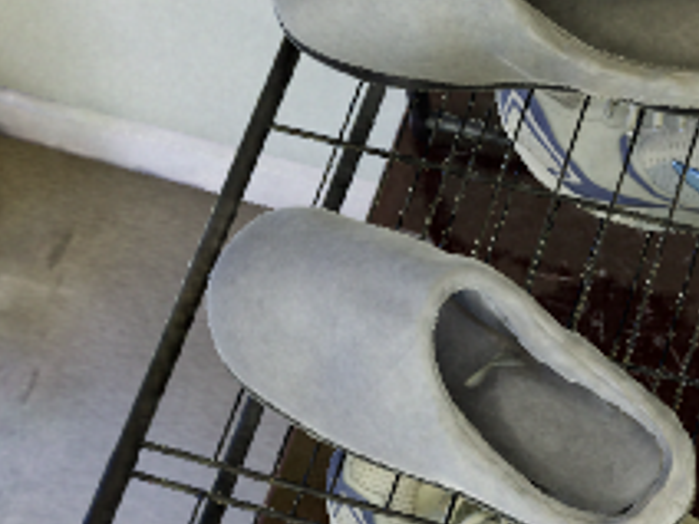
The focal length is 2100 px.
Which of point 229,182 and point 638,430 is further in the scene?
point 229,182

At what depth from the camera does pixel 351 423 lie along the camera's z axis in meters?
0.97

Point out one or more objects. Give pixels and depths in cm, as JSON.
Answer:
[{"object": "grey slide", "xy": [473, 383], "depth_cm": 98.1}]

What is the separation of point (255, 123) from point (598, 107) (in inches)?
9.14

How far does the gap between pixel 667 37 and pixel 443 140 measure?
0.41 metres

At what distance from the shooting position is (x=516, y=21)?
1028 mm

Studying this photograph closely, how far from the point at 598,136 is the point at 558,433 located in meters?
0.30

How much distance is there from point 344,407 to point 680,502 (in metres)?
0.16

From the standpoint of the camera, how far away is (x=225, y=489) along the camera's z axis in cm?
119.4

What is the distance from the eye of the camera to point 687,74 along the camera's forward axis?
103.1cm

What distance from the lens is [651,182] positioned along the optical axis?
3.954 ft

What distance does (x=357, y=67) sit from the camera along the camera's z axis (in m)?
1.09

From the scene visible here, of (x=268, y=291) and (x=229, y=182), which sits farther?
(x=229, y=182)

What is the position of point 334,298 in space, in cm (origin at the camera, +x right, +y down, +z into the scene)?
(-0.7, 1.7, 96.5)

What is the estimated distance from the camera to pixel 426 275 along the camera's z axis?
94.4 centimetres

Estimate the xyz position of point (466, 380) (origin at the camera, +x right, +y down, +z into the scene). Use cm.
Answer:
(5.5, 5.6, 98.1)

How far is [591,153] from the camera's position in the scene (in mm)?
1219
